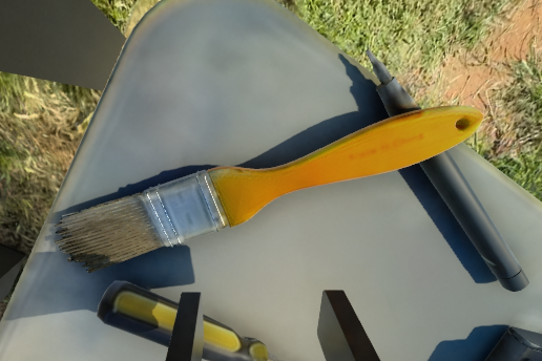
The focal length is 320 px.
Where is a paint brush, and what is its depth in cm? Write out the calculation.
Position in the image: (186, 206)
Opposite edges: (59, 250), (480, 112)
Size in pixels = √((480 − 59)² + (250 − 112)²) = 443 px
Actual size ≈ 17.8 cm
Depth = focal length × actual size ÷ size in pixels = 320 × 17.8 ÷ 443 = 12.9 cm
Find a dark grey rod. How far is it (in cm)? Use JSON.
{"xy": [471, 208], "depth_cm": 14.3}
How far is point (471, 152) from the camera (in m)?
0.147
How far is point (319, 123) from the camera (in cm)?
13.6
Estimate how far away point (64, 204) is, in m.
0.139
